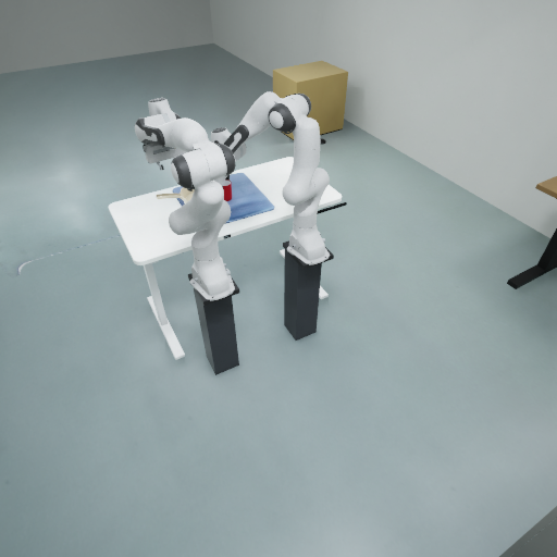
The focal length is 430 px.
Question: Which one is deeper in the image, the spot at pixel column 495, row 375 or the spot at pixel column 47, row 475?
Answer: The spot at pixel column 495, row 375, I'd say.

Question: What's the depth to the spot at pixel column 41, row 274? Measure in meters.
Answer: Its depth is about 2.93 m.

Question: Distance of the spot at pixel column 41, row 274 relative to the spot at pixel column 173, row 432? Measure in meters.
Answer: roughly 1.61 m

